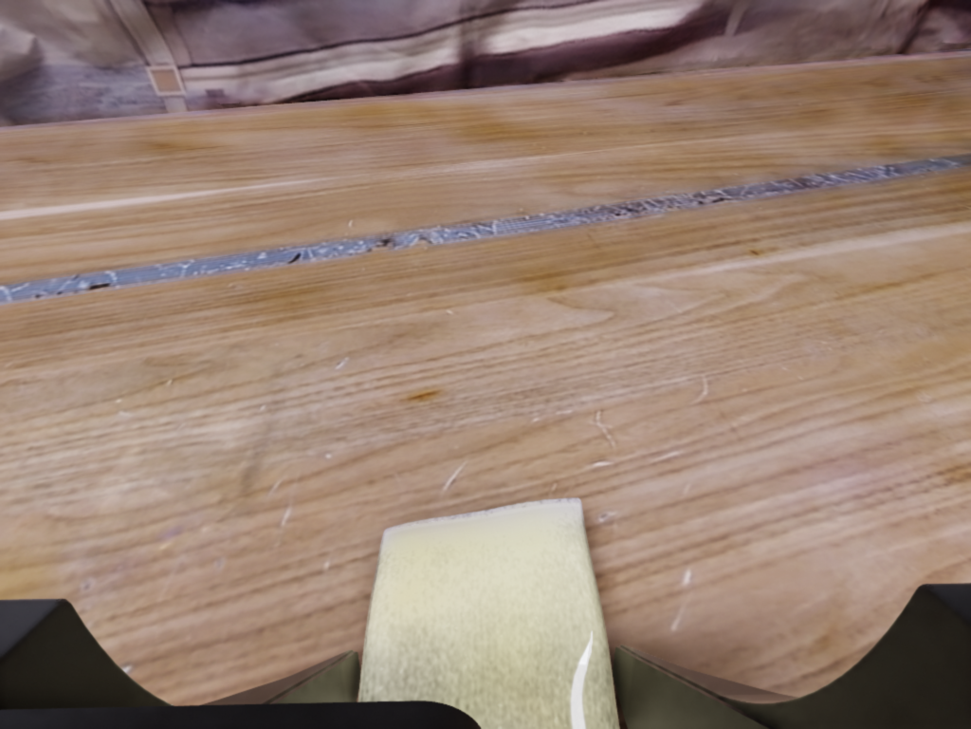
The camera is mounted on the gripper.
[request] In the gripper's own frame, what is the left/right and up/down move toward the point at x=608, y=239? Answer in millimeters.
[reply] 87 mm right and 94 mm up should do it.
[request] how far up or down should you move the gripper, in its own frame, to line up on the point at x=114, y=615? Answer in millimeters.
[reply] The TCP, moving up or down in the gripper frame to center on the point at x=114, y=615, needs to go 11 mm down.
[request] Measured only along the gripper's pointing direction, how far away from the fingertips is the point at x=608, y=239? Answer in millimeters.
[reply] Around 235 mm to go.
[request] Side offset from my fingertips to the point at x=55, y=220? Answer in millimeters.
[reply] Probably 295 mm left.
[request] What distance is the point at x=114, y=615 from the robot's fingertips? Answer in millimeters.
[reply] About 133 mm from the point at x=114, y=615.
